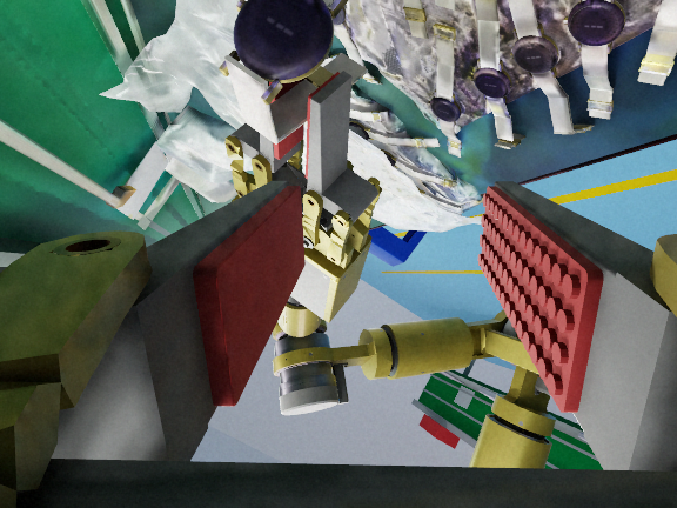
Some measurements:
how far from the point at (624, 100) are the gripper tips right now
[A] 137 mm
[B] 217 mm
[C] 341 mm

C

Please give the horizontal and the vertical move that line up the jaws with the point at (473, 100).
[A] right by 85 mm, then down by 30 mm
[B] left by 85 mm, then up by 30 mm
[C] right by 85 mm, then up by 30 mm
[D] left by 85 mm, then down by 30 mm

C

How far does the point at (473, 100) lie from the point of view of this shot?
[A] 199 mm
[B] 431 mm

B

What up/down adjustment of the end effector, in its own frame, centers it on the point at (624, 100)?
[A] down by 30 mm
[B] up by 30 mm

B

